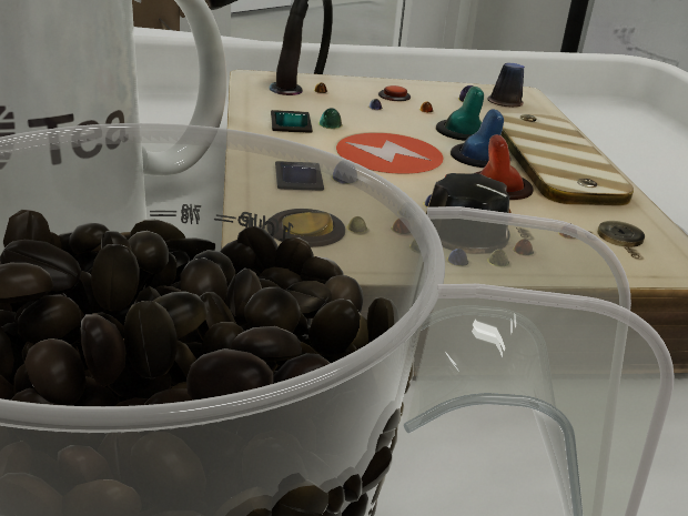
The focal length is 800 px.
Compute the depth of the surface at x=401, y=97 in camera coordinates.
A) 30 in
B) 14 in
B
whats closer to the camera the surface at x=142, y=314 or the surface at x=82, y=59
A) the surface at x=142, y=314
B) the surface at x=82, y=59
A
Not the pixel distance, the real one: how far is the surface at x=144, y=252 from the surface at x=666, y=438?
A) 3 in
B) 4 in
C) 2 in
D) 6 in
D
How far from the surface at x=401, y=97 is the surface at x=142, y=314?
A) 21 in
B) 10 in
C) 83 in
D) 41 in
B
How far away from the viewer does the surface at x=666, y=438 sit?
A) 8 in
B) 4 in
A
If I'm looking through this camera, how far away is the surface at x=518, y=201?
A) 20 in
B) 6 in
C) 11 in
C
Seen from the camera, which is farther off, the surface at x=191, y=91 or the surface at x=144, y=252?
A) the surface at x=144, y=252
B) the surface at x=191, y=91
B
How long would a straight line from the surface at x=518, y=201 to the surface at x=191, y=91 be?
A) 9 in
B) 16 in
A
